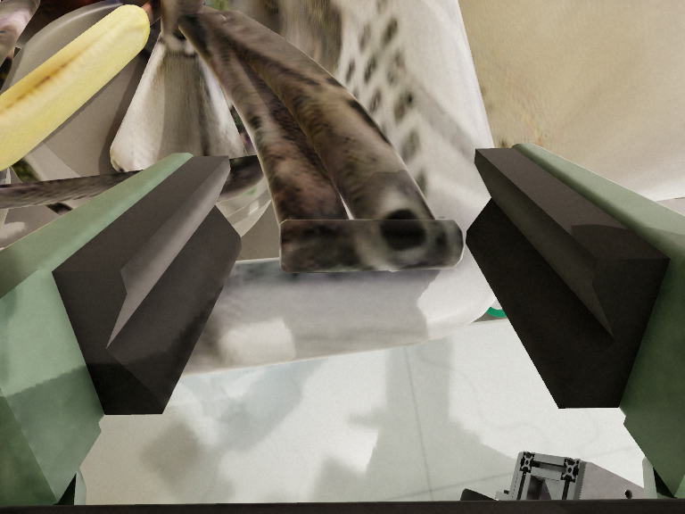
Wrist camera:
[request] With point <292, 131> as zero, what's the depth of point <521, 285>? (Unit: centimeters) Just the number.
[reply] -6.7
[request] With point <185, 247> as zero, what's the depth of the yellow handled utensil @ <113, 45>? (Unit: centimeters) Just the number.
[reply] 10.9
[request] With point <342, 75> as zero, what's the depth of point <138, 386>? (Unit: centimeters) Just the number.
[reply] -12.4
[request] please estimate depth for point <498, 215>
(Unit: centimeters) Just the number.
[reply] 8.9
